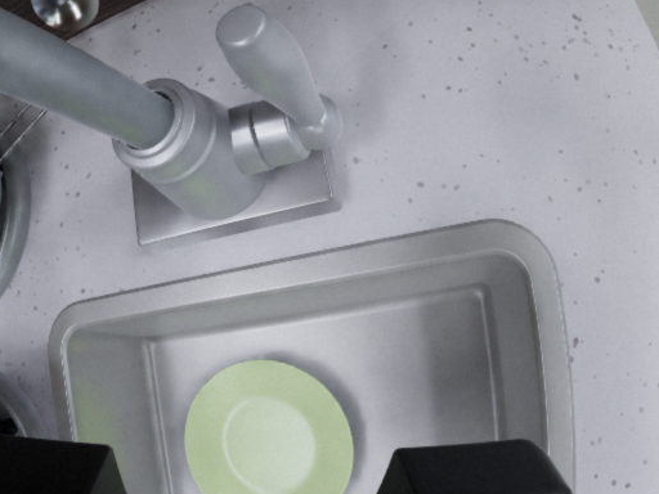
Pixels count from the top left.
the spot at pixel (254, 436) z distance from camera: 25.6 cm
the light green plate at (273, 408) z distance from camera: 25.6 cm
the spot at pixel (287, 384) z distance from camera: 25.1 cm
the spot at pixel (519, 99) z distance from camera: 19.2 cm
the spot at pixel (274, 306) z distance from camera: 23.1 cm
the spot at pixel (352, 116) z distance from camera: 20.6 cm
